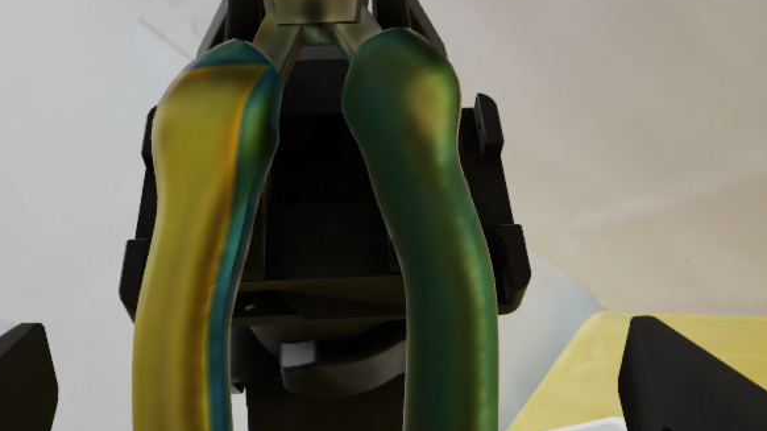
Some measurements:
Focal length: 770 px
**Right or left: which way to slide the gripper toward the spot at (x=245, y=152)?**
Left.

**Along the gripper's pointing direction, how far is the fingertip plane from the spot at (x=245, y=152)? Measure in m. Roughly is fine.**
~0.03 m.

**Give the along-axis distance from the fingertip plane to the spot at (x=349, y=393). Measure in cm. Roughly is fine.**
~9 cm.

